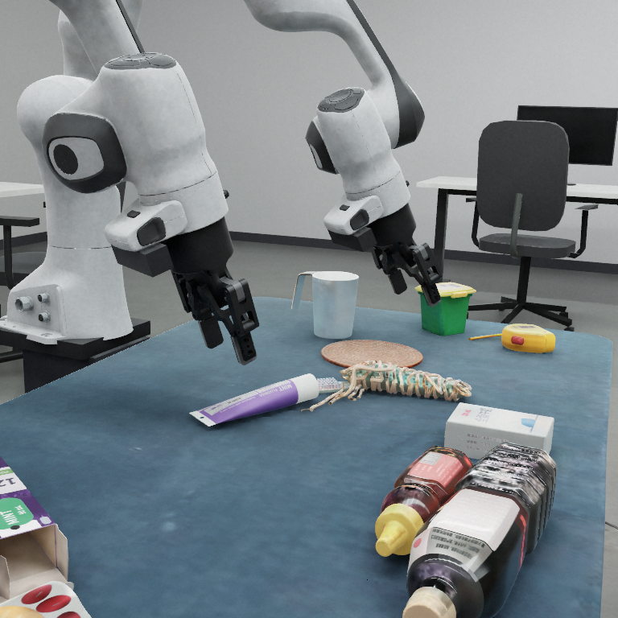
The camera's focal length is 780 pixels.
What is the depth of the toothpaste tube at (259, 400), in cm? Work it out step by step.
Real span ~ 13.0 cm
Opposite edges: (199, 420), (297, 389)
Span in the image = sqrt((297 - 199)**2 + (420 - 389)**2) = 103 px
Depth = focal length * real span / span in the image = 780 * 13.0 / 103 = 98.4 cm
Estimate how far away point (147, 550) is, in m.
0.651
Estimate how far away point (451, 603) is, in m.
0.518
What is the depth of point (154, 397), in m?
1.007
